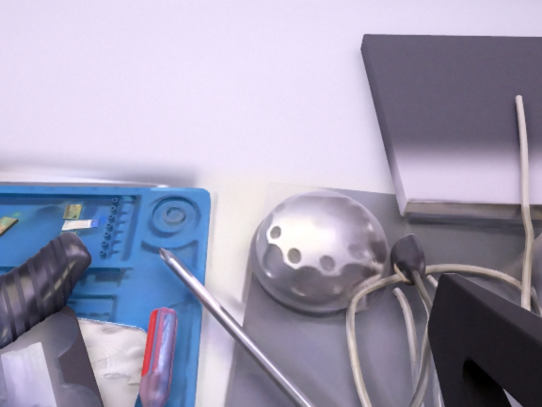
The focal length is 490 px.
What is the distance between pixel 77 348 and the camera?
25.5cm

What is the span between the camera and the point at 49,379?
239mm

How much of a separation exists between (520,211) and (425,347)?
0.460 ft

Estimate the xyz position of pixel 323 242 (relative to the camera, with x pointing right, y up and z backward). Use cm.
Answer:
(2.9, -2.2, -27.4)

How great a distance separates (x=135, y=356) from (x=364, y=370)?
124 mm

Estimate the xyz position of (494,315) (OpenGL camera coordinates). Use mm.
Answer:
(31, -15, -69)

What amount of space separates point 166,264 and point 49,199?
10.5cm

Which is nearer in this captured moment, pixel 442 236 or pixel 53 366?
pixel 53 366

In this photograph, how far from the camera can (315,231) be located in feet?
0.91

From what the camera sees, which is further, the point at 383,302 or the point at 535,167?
the point at 535,167

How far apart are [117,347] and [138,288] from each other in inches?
1.55

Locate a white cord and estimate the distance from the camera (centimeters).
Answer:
(525,284), 28.9 centimeters

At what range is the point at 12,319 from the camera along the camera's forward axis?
24.8 cm

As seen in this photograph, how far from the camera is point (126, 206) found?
1.103 ft

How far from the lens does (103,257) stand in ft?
1.01

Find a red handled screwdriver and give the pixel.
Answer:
[162, 362]

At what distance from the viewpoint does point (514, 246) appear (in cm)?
32.9

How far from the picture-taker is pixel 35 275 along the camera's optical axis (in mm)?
266

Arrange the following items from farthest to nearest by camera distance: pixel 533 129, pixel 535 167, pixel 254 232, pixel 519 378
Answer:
pixel 533 129 > pixel 535 167 > pixel 254 232 > pixel 519 378
